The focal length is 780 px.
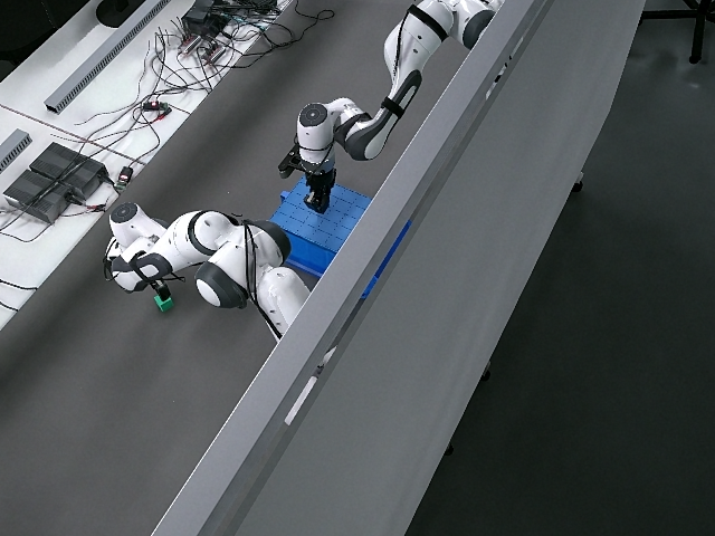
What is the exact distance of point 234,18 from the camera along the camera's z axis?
2.872 metres

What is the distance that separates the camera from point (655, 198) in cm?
333.7

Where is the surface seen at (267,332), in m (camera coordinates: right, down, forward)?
(-0.250, 0.179, 2.182)

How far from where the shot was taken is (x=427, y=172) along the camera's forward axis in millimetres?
958

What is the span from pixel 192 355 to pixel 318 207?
53.4 centimetres

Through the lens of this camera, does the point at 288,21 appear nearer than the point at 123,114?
No

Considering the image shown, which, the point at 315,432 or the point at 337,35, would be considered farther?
the point at 337,35

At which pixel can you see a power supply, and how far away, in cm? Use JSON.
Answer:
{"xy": [20, 197], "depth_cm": 241.6}

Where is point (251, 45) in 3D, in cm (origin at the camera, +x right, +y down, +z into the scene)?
(-38.6, -81.4, 286.3)

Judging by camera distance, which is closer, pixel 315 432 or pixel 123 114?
pixel 315 432

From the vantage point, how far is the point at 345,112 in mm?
1924

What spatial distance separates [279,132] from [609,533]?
1.710m

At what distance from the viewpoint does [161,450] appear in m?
2.000

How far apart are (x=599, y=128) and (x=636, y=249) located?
58.5 centimetres

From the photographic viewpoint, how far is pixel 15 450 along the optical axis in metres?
2.012

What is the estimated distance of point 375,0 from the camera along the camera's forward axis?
296.3 cm

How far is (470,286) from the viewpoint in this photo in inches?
59.60

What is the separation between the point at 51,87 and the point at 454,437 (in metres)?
1.883
